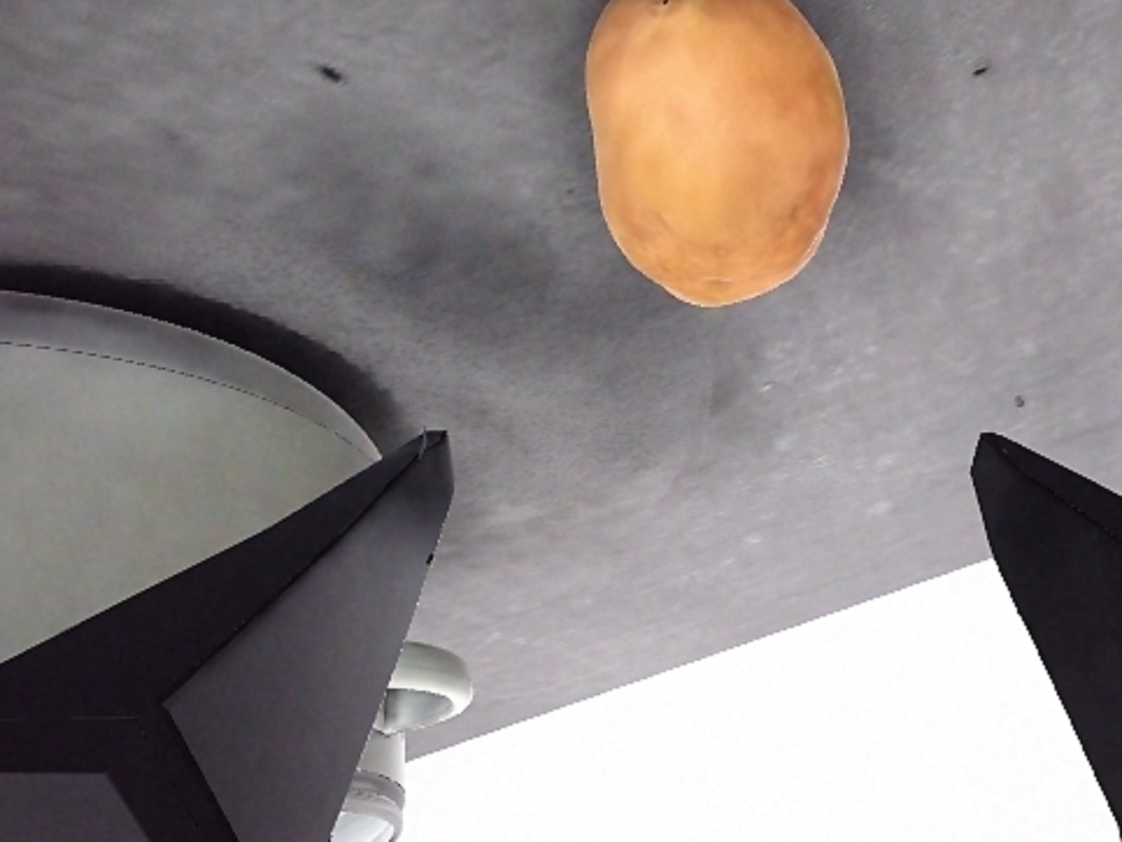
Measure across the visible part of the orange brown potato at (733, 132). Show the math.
Actual size ≈ 5.8 cm
Endpoints: (596, 150), (847, 118)
Apparent size = √((847 − 596)² + (150 − 118)²) = 253 px
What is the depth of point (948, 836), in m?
0.645
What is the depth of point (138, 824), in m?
0.078
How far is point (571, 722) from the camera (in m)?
0.788
